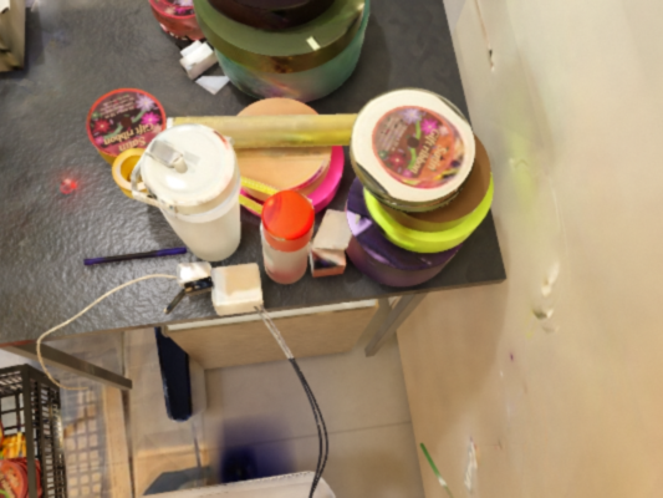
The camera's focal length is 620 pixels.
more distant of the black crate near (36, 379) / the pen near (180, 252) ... black crate
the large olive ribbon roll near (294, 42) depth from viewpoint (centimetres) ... 76.8
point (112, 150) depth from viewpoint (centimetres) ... 78.3
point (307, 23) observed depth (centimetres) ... 77.9
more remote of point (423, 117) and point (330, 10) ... point (330, 10)
